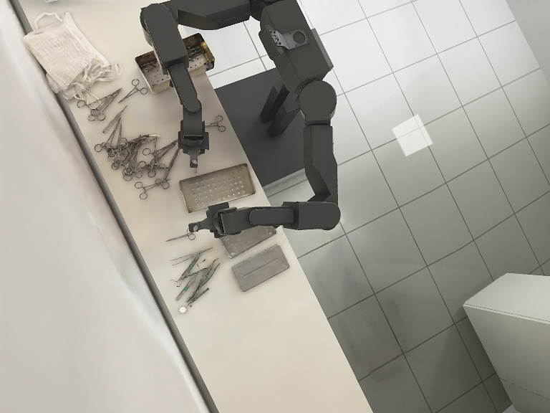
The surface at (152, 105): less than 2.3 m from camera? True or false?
True.

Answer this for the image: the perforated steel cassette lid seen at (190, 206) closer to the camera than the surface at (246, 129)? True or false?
True.

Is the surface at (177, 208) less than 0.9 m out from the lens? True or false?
False.

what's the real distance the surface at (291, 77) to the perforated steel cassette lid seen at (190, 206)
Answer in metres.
About 0.57 m.

